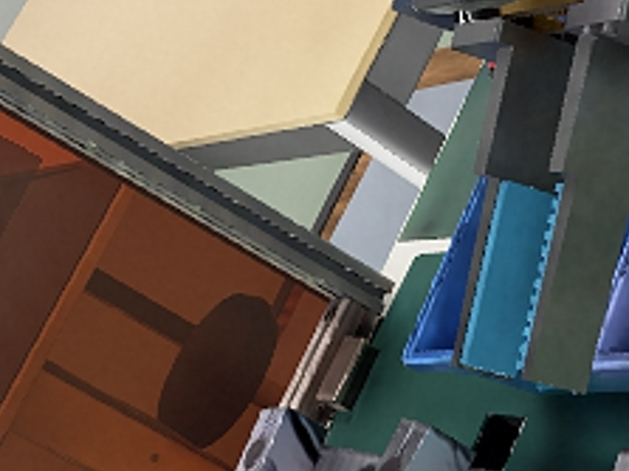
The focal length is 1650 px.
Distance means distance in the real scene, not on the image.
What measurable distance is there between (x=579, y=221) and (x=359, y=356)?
464 mm

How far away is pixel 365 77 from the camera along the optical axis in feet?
3.929

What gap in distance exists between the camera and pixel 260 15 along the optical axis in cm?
145.5

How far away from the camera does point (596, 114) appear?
0.393m

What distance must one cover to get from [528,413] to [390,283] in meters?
0.190

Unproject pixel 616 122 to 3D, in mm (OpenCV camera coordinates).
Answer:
(73, -27, 395)

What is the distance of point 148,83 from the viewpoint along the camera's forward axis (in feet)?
5.401

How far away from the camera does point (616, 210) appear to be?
39.7 cm

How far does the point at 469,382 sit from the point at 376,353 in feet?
0.325

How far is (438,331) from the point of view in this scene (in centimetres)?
70.0

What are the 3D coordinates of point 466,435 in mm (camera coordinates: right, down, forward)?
(68, 90, 742)

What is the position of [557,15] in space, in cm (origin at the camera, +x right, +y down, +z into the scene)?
(6.2, -5.6, 41.3)

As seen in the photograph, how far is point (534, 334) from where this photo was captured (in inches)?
15.45

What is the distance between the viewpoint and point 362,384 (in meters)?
0.850

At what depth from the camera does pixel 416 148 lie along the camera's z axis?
121.1cm
